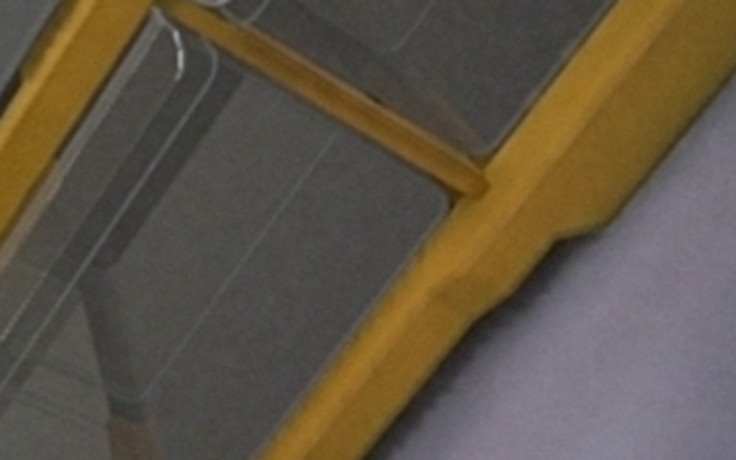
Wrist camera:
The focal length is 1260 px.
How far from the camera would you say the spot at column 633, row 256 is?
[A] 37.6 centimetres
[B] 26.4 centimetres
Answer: B
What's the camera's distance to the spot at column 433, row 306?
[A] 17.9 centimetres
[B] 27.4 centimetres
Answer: B
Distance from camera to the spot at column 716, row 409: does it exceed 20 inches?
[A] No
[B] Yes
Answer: A
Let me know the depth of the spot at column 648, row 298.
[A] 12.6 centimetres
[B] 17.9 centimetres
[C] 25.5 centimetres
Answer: C
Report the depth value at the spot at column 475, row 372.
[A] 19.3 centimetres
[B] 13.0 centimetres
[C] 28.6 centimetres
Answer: C
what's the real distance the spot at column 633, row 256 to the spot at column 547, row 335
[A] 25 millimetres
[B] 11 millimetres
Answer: A
